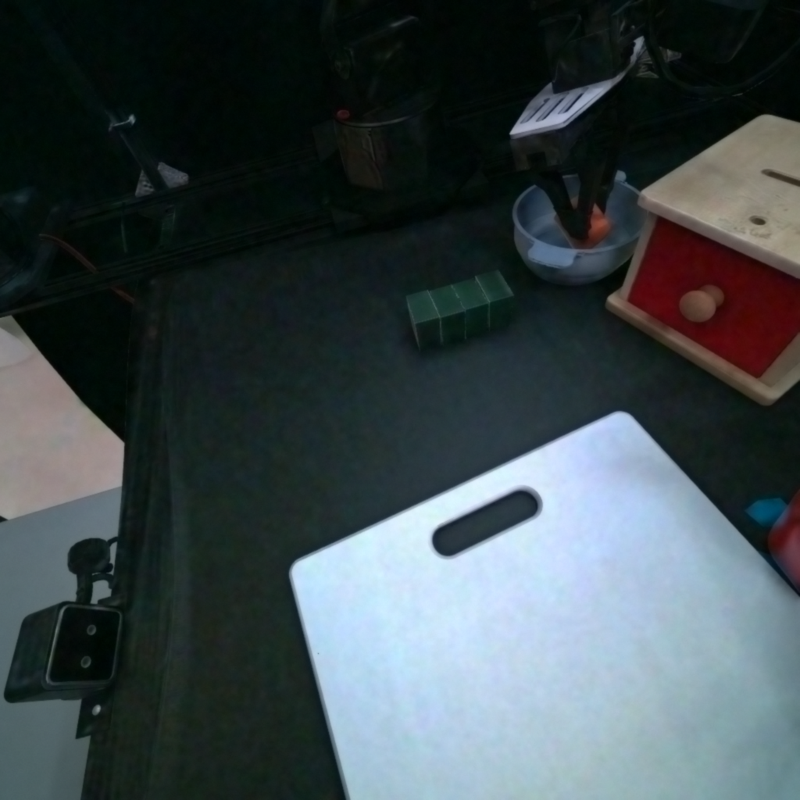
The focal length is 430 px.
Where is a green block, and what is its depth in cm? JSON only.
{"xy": [447, 308], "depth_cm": 37.5}
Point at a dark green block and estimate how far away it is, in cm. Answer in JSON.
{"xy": [423, 305], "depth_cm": 38.1}
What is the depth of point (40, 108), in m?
0.551
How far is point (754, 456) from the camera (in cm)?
30.4
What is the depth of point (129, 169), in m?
0.619
